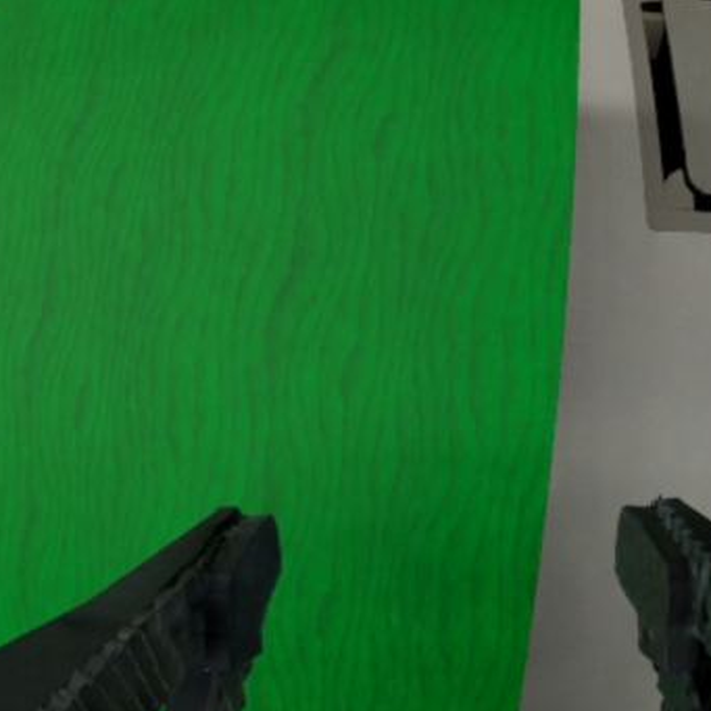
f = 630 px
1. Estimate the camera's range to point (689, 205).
about 24.0 centimeters
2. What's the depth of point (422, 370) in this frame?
about 15.7 centimeters
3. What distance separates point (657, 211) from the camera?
about 24.2 centimeters
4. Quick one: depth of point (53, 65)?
about 18.7 centimeters
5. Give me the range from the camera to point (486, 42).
about 15.9 centimeters
